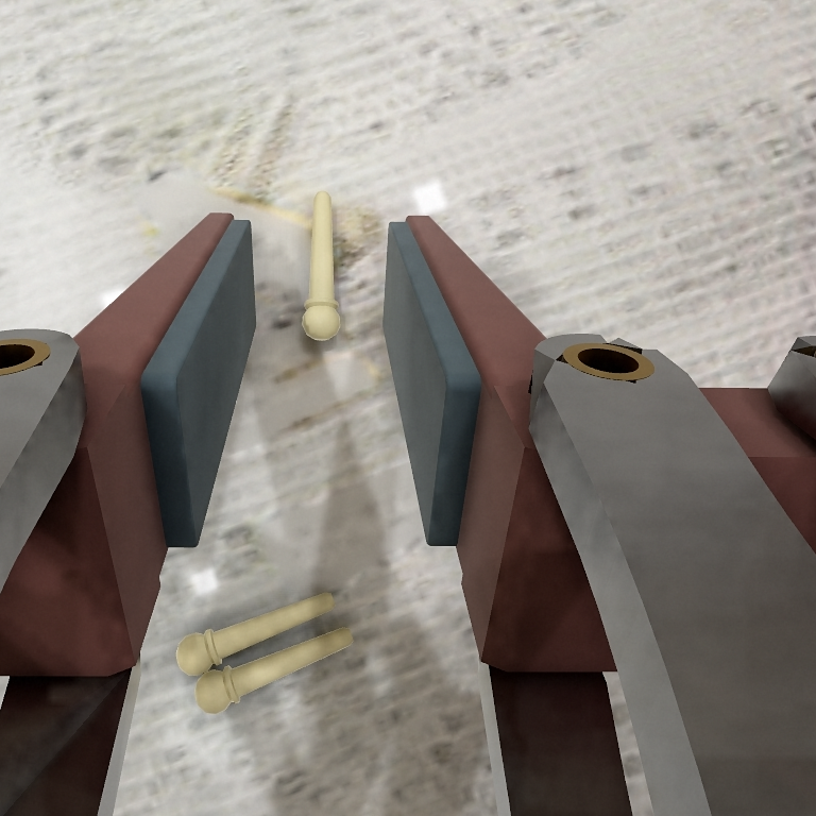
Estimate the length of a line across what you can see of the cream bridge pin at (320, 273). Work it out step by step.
True size ≈ 3.0 cm
Endpoints: (320, 191), (320, 341)
Size in pixels = 341 - 191 = 150 px
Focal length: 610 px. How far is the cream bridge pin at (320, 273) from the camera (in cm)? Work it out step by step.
Distance = focal length × true size / size in pixels = 610 × 3.0 / 150 = 12.2 cm
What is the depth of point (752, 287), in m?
0.126
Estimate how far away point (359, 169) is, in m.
0.126
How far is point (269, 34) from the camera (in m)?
0.128
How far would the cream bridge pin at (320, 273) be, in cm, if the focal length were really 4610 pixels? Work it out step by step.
Distance = focal length × true size / size in pixels = 4610 × 3.0 / 150 = 92.2 cm
